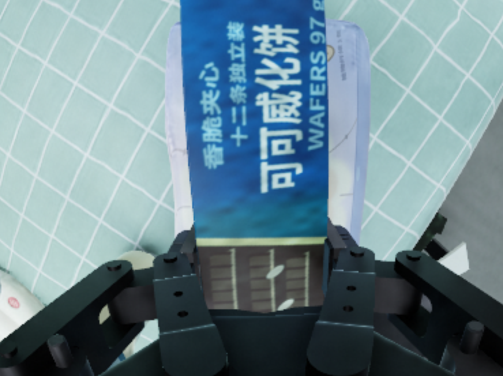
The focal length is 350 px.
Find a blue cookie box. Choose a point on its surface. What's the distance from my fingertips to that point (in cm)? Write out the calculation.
Where the fingertips would meet: at (262, 241), depth ≈ 15.4 cm
Blue cookie box: at (258, 94), depth ≈ 10.9 cm
Forward = object depth − fingertip depth = 10.9 − 15.4 = -4.5 cm
Right of the fingertips ≈ -0.1 cm
Down from the fingertips ≈ -5.3 cm
Total distance = √(forward² + right² + down²) = √((-4.5)² + (-0.1)² + (-5.3)²) = 7.0 cm
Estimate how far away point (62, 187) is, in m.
0.279
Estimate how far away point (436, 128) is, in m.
0.268
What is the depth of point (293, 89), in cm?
11.0
